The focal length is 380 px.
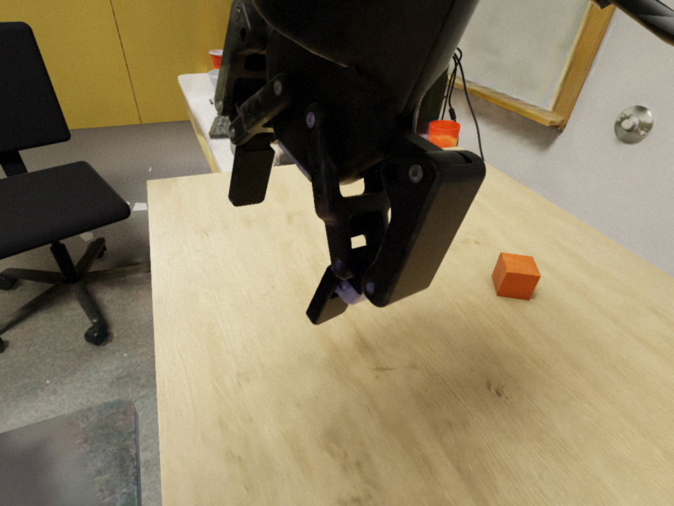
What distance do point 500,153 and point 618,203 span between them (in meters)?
0.373

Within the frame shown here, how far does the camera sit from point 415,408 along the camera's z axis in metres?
0.344

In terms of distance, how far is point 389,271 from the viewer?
0.441 feet

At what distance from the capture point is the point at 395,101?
0.415 ft

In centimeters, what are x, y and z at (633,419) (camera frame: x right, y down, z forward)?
(26.9, 15.1, 34.9)

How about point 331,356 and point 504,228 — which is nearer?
point 331,356

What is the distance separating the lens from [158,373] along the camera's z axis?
14.01 inches

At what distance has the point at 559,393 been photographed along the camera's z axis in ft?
1.199

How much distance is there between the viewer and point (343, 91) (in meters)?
0.137

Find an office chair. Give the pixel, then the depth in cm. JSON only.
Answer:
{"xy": [40, 197], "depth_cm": 135.0}

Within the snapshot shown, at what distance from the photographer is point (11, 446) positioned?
1.249ft

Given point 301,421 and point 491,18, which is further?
point 491,18

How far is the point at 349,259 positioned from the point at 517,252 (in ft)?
1.536

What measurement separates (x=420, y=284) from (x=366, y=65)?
79 millimetres

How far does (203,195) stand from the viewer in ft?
2.039

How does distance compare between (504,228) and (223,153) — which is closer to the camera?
(504,228)

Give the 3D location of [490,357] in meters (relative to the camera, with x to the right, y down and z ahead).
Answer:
(0.157, 0.107, 0.395)

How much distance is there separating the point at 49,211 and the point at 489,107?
1.468m
